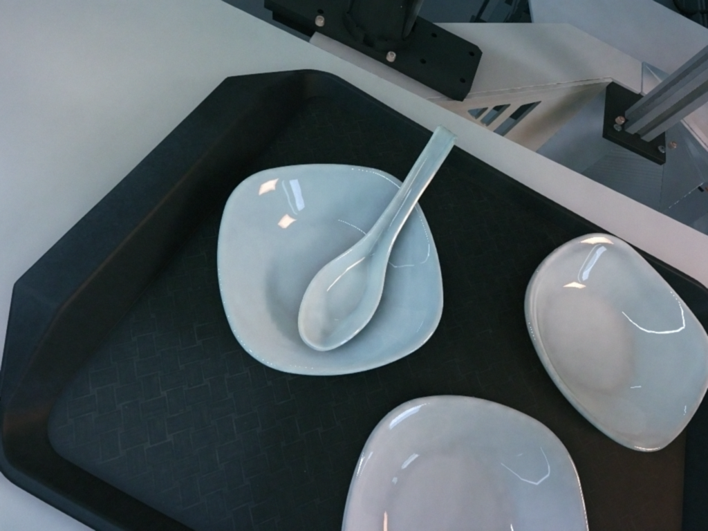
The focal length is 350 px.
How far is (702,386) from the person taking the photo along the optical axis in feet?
0.731

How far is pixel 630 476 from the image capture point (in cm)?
22.5

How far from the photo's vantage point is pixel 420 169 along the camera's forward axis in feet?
0.719

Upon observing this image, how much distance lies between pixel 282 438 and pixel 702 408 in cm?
28.9

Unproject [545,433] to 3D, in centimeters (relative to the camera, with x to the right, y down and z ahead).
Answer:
(10.3, 9.0, 18.8)

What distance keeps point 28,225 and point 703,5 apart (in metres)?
0.883

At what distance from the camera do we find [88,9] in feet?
0.871

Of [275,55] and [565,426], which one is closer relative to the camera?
[565,426]

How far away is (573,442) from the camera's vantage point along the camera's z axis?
224 mm

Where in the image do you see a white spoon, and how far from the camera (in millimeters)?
(355, 294), 216 millimeters

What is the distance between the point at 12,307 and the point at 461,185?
0.282 metres

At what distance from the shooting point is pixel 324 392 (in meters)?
0.203

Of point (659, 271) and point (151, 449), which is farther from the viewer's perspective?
point (659, 271)

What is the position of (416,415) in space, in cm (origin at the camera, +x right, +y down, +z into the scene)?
(3.2, 7.7, 18.0)

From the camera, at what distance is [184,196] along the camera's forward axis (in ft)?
0.670

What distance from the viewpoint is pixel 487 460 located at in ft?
0.659

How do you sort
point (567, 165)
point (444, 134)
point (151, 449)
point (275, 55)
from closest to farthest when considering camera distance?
point (151, 449), point (444, 134), point (275, 55), point (567, 165)

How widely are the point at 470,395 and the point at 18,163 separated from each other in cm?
31.4
